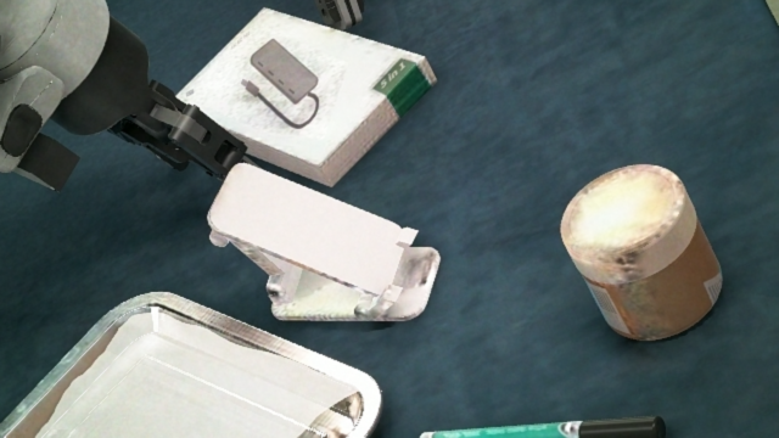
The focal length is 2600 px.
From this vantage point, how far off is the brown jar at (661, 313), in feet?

4.7 feet.

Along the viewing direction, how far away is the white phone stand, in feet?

5.1 feet.

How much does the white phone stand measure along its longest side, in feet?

0.5 feet.

